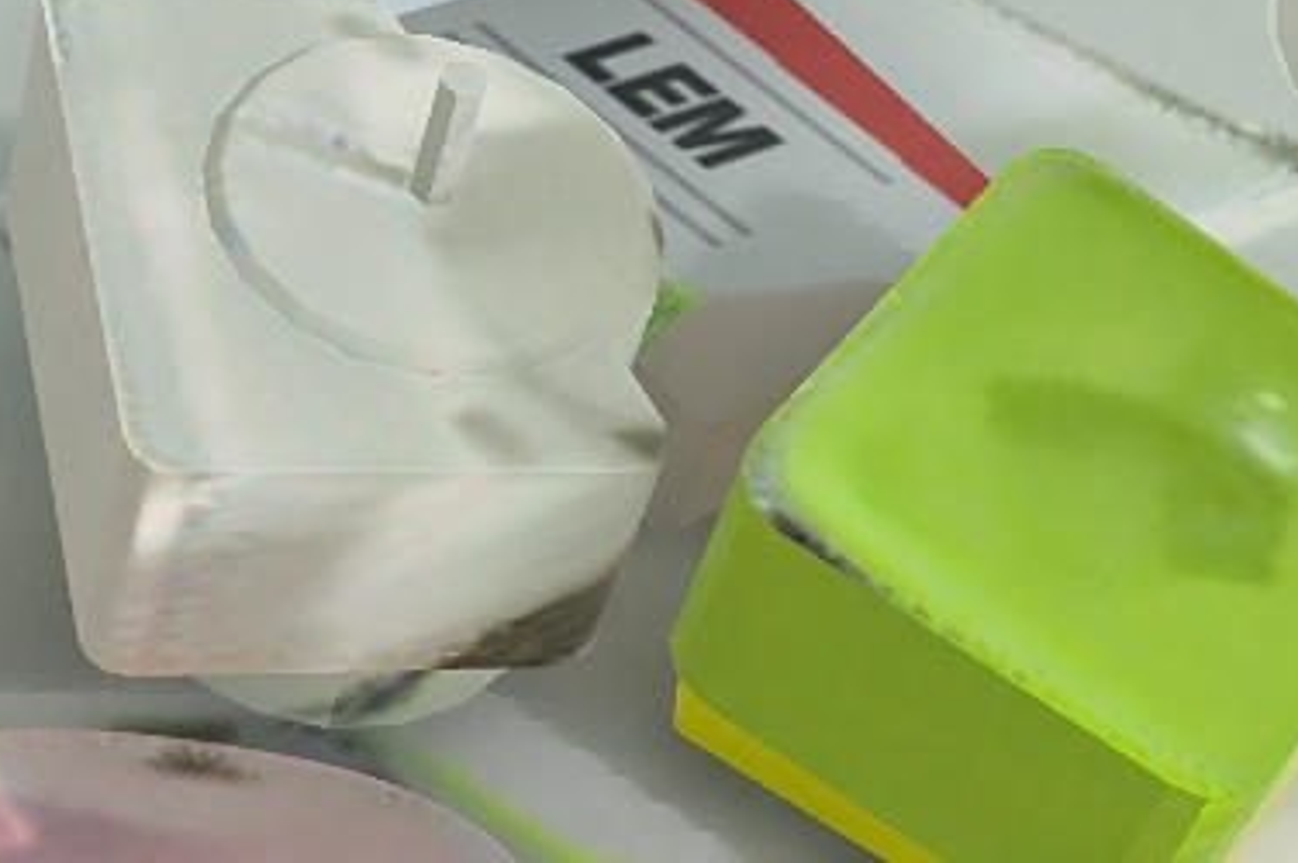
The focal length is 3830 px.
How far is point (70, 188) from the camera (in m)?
0.32
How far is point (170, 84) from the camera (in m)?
0.33
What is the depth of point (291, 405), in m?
0.31
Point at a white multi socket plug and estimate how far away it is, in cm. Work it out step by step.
Pixel: (422, 516)
Edge pixels: (28, 343), (637, 343)
Apparent size = 637 - 28 = 609 px
Actual size: about 5.4 cm
Distance from the camera = focal length * actual size / apparent size = 3830 * 5.4 / 609 = 34.0 cm
